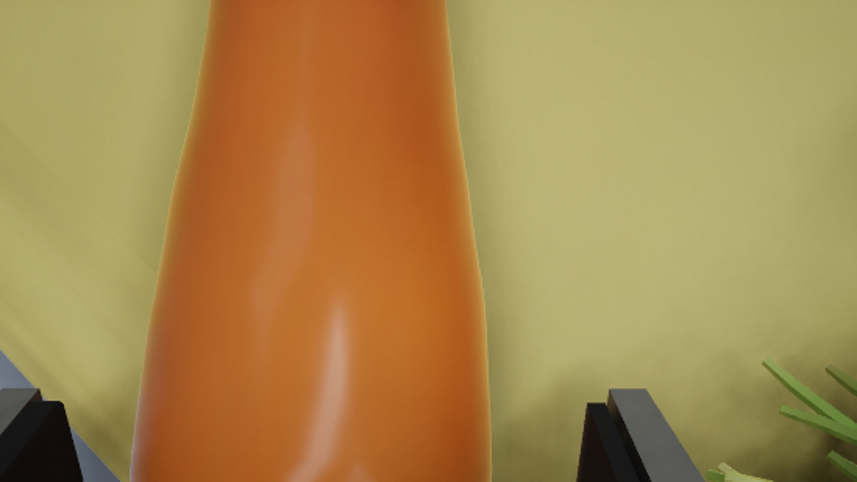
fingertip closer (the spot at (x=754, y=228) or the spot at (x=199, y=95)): the spot at (x=199, y=95)
